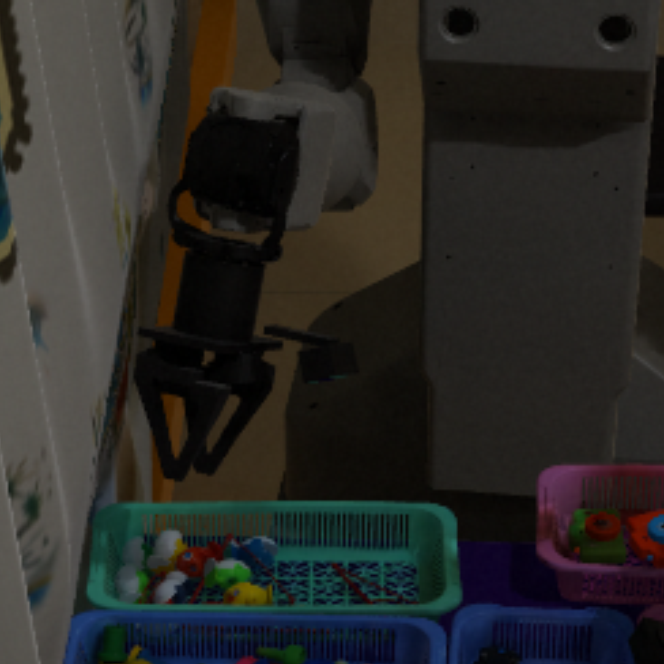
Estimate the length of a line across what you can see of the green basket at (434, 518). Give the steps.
Real size: about 27.9 cm
Edges: (90, 549), (459, 563)
Apparent size = sqrt((459 - 90)^2 + (563 - 549)^2) = 369 px
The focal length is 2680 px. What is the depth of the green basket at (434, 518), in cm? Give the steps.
Distance = focal length * real size / apparent size = 2680 * 27.9 / 369 = 202.6 cm
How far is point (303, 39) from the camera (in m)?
2.224
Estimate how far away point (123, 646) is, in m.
1.975
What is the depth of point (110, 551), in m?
2.051
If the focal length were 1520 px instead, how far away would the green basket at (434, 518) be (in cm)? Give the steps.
Distance = focal length * real size / apparent size = 1520 * 27.9 / 369 = 114.9 cm
